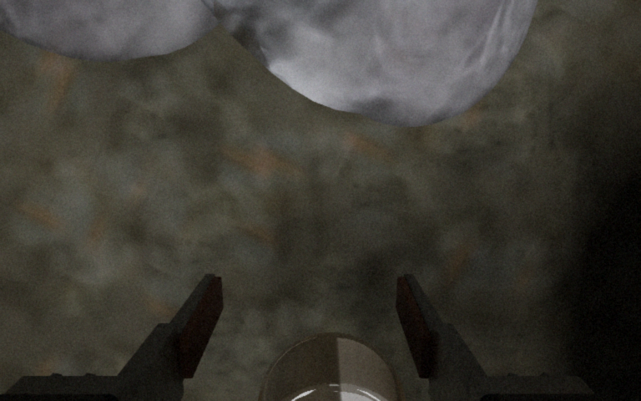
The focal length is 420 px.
To line the hand up with the spot at (251,75), how far left or right, and how far up or down? I need it in metres. Positive means right and down.
-0.038, -0.091
Exercise: find the lateral displacement from the fingertips to the spot at (444,181). I need it in metres. Use signs: + is right.
0.083
Before approaching the spot at (12,183), how far must I move horizontally and vertically to be lined up? I need it in metres. Use signs: + is right and down.
-0.189, -0.026
In the gripper's camera frame: up or down to point at the spot at (444,181)?
up
How far forward must the end effector still travel before its fingertips draw even with the spot at (251,75)? I need it in metres.
0.107
